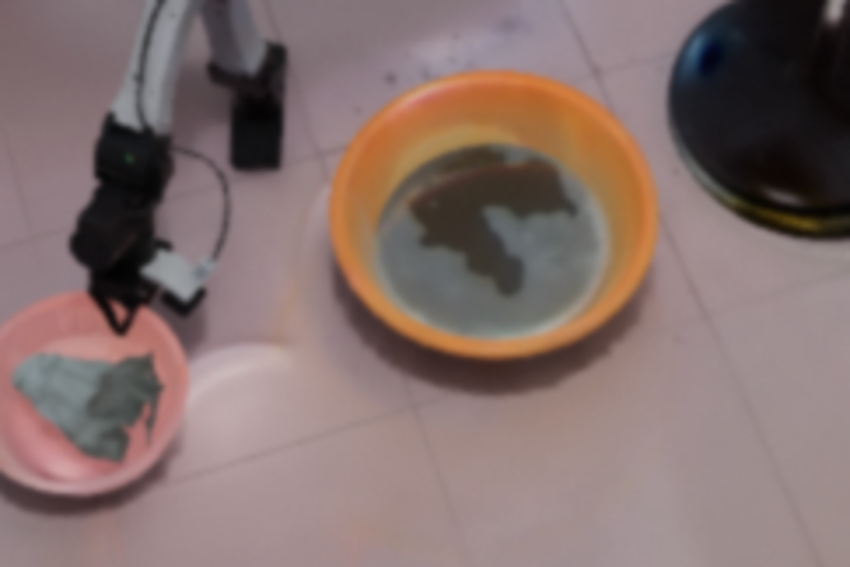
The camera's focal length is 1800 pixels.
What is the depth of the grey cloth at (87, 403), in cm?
232.0
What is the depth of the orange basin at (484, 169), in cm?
227.2
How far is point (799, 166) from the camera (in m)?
2.389
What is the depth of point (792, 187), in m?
2.382
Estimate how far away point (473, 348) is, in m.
2.187
